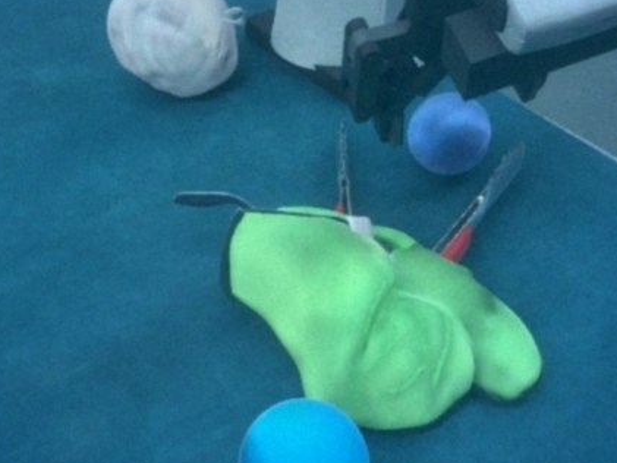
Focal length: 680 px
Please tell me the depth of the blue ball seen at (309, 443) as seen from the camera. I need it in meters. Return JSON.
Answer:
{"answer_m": 0.298}
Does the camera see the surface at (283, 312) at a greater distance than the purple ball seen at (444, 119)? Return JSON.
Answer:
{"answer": false}
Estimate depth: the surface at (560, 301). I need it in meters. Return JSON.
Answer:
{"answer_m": 0.433}
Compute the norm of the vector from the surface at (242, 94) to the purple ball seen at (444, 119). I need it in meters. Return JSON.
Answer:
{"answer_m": 0.216}
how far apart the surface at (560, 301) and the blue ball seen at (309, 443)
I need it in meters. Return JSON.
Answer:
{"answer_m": 0.214}
